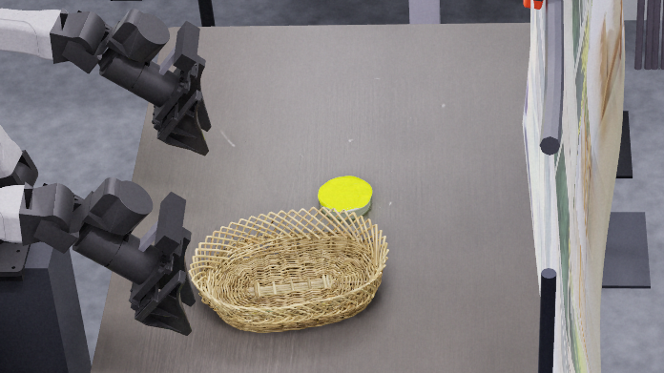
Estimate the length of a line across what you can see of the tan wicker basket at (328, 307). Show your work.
Real size ≈ 30.1 cm
Opposite edges: (194, 284), (386, 255)
Apparent size = sqrt((386 - 194)^2 + (284 - 255)^2) = 194 px
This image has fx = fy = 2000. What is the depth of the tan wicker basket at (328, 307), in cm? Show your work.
Depth = focal length * real size / apparent size = 2000 * 30.1 / 194 = 310.3 cm
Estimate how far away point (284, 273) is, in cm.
317.3
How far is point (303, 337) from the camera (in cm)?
307.0
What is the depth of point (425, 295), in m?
3.130
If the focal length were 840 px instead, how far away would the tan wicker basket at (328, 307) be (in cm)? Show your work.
Depth = focal length * real size / apparent size = 840 * 30.1 / 194 = 130.3 cm
